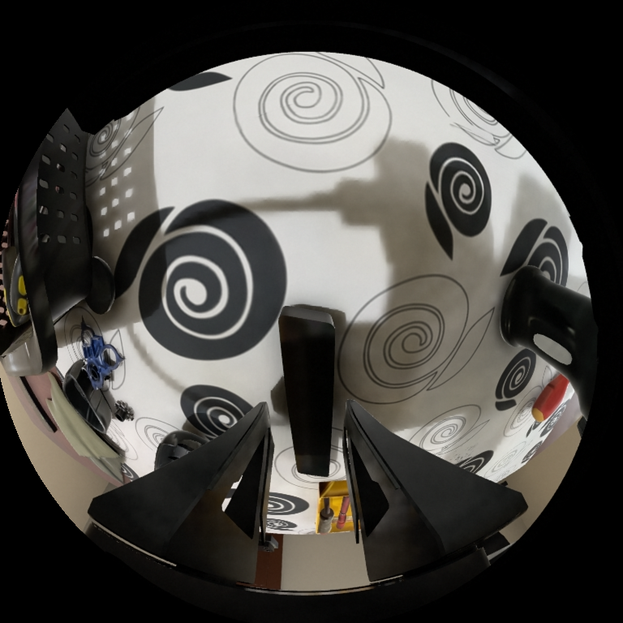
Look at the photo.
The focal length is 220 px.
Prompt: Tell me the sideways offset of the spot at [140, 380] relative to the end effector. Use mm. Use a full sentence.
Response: The arm's lateral step to align the jaws with the spot at [140, 380] is 99 millimeters to the left.

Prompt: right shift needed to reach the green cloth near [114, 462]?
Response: No

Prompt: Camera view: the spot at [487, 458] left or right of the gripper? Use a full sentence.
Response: To reach the spot at [487, 458], the hand has to go right.

